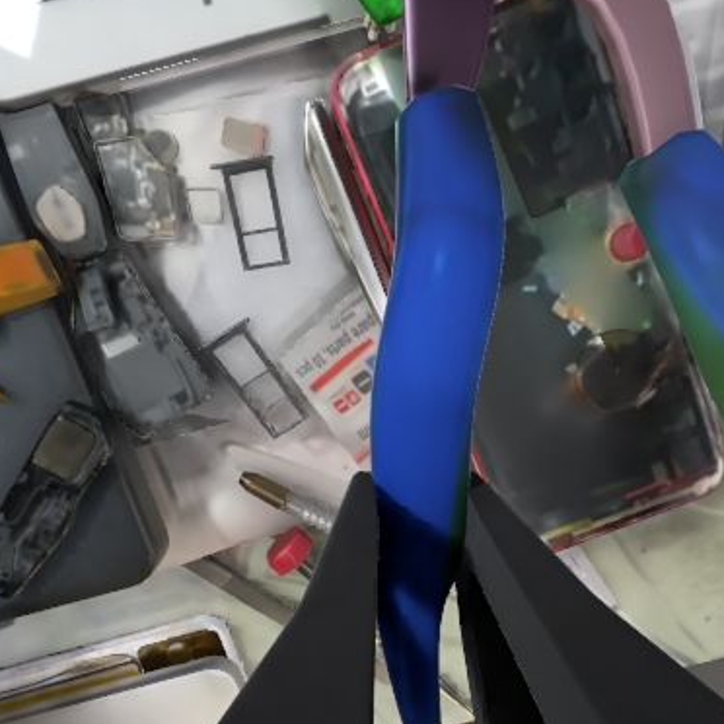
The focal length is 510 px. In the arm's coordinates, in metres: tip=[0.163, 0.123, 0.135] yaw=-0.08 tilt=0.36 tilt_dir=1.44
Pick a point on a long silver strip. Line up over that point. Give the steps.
Long silver strip: pixel (351, 215)
Spot straight below the gripper: (380, 379)
Gap right in the image: about -0.010 m
Gap up in the image: about 0.052 m
Image right, in the arm's axes = (cos(yaw), sin(yaw)) = (cos(-0.08), sin(-0.08)) = (0.997, -0.080)
Image up, in the arm's axes = (-sin(yaw), cos(yaw)) = (0.080, 0.997)
Move = gap right * image right + gap up * image up = -0.010 * (0.997, -0.080) + 0.052 * (0.080, 0.997) = (-0.006, 0.053) m
Target = tip + move = (0.163, 0.123) + (-0.006, 0.053) = (0.157, 0.176) m
Length of the move = sqrt((-0.006)^2 + 0.053^2) = 0.053 m
Lined up before the move (within 0.02 m)? 0.053 >= 0.02, so no
